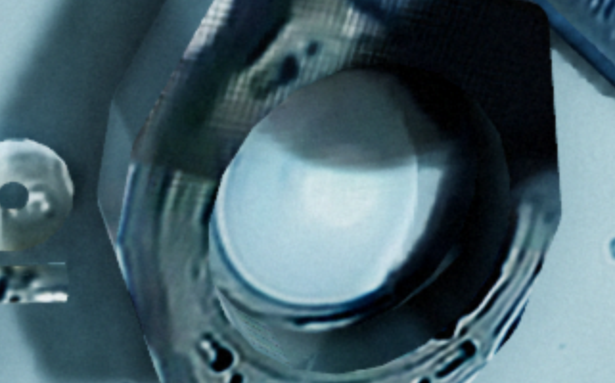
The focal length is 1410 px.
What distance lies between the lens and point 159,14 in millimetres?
123

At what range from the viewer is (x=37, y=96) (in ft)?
0.41

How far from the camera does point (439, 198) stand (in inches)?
5.36

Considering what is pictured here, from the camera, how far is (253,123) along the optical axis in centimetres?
11.9

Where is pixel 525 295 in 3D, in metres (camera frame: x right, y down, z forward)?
(0.021, 0.010, 0.135)

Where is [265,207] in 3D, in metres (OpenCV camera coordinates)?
(-0.004, 0.002, 0.131)

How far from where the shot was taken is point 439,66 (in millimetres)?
121

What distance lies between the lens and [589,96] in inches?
5.56

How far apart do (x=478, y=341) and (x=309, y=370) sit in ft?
0.06

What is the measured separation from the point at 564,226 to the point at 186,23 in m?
0.05

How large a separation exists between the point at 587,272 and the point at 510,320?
0.062 ft

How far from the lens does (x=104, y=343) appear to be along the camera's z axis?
0.451ft

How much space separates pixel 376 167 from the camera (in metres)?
0.13

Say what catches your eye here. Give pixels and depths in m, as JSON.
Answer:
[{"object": "black watch case", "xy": [290, 144], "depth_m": 0.129}, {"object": "small washer", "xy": [16, 234], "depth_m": 0.127}]

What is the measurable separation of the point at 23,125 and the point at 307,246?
2.9cm
